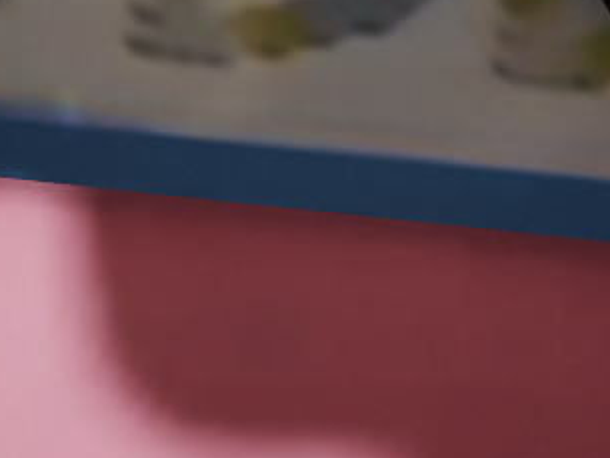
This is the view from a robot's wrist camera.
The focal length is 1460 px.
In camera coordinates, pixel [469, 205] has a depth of 0.178 m.
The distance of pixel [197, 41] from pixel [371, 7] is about 0.022 m.
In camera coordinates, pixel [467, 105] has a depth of 0.178 m.
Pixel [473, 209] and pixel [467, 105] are 0.013 m apart.
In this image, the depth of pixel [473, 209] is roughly 0.178 m.
